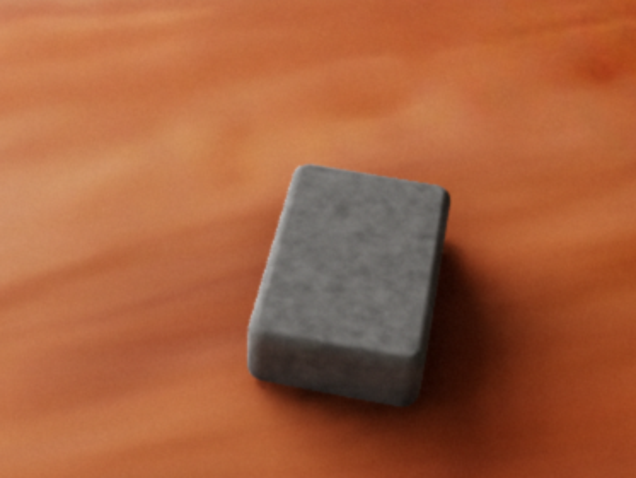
1. need distance the spot at x=416, y=303 to the grey sanding sponge near x=362, y=227
[cm]
1.8cm.
2. What's the distance to the grey sanding sponge near x=362, y=227 from the camera position? [cm]
22.1cm.
3. Tell me how far into the scene the spot at x=364, y=186 sits, measured from the camera. [cm]
22.8cm.
4. distance from the spot at x=297, y=287 to the spot at x=364, y=186? [cm]
2.7cm.
5. Let me know the depth of the spot at x=375, y=195. [cm]
22.6cm.
6. I need to know: is the spot at x=297, y=287 over 50cm from the camera?
No.
7. What is the distance between the camera and the spot at x=416, y=303? [cm]
20.9cm.
